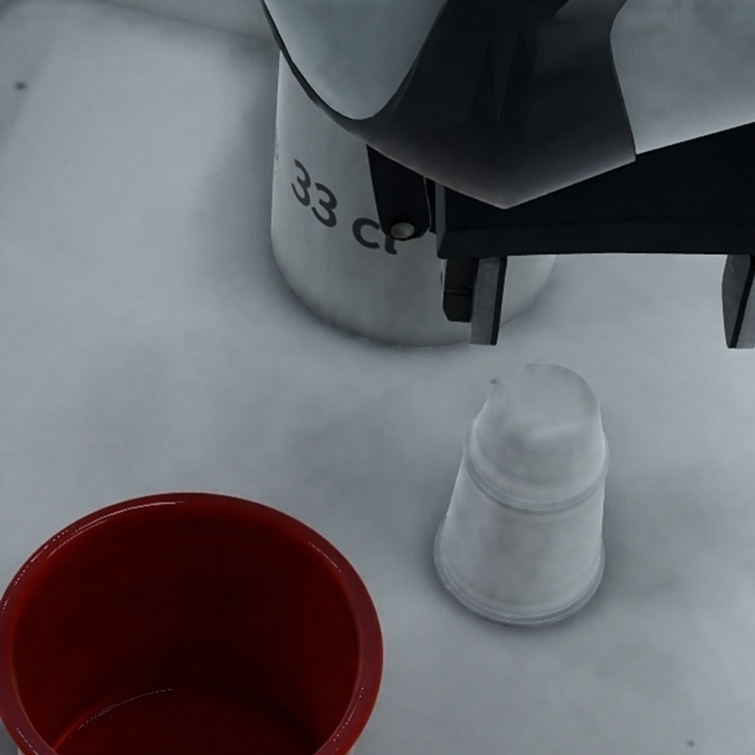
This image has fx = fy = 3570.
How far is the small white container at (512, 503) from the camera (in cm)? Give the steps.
Real size ≈ 3.9 cm
Edges: (453, 491), (604, 498)
Size in the image = √((604 − 453)² + (498 − 491)²) = 151 px
Depth = focal length × real size / size in the image = 3570 × 3.9 / 151 = 92.2 cm
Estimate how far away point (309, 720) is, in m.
0.91
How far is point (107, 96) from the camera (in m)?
1.04
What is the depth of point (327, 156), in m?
0.94
